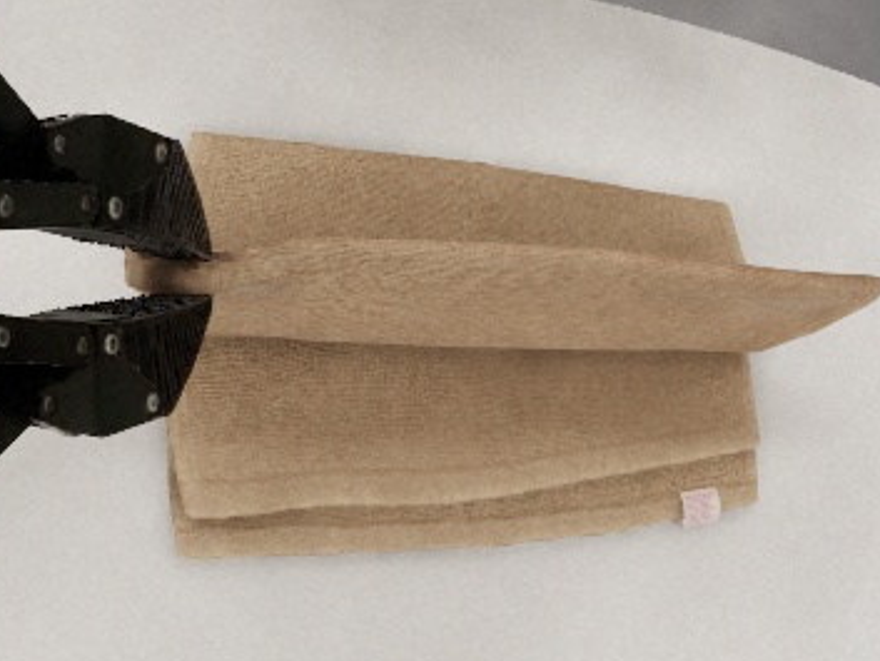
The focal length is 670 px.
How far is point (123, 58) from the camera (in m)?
0.34
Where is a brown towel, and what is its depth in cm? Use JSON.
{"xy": [542, 293], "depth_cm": 25.5}
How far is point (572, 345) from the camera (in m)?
0.32
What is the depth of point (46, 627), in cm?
24.3
